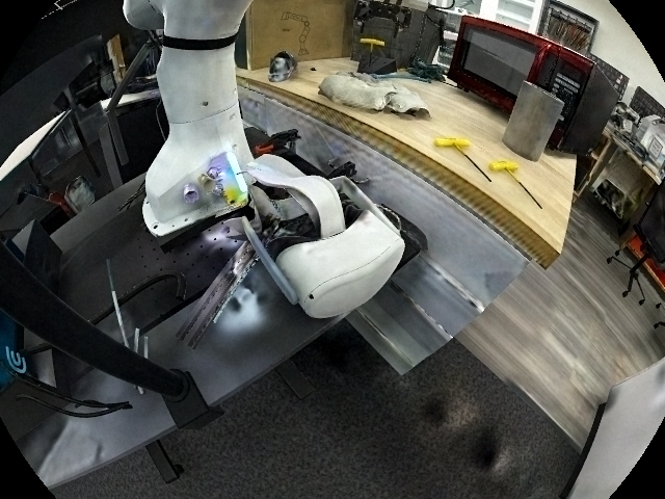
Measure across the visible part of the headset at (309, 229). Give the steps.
Real size ≈ 22.0 cm
Edges: (249, 169), (374, 295)
Size in the image = √((374 - 249)² + (295 - 169)²) = 177 px
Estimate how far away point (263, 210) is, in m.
0.388
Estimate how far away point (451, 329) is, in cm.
50.8
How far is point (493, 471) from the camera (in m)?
0.628
